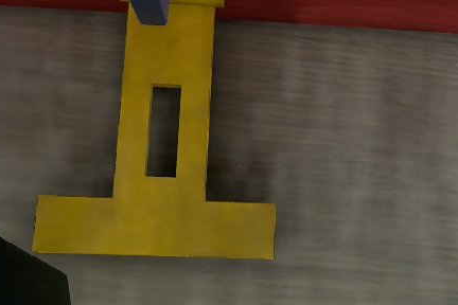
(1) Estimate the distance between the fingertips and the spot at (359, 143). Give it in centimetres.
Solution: around 8.7 centimetres
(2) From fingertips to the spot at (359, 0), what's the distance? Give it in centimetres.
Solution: around 9.8 centimetres
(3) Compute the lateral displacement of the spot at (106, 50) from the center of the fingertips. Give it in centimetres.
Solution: 5.7 centimetres left
